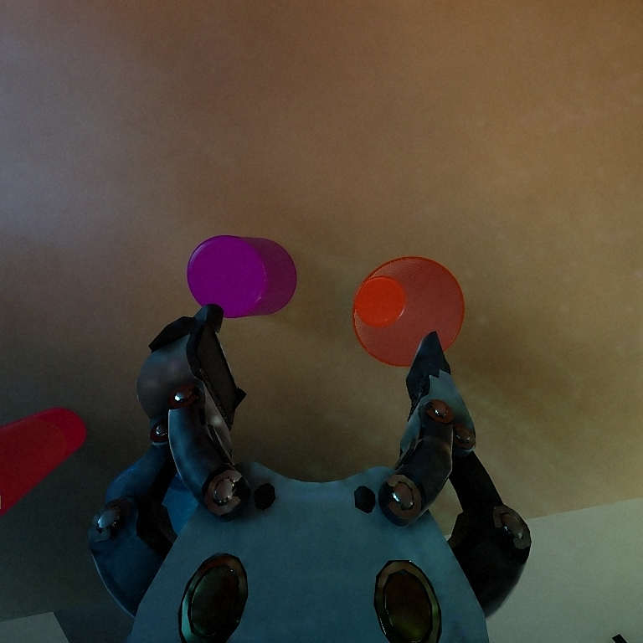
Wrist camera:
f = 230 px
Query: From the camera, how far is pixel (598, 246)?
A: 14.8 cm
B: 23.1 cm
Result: B
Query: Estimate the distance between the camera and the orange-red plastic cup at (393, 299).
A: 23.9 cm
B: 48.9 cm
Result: A
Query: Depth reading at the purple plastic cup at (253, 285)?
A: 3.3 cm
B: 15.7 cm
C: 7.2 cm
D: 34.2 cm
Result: B
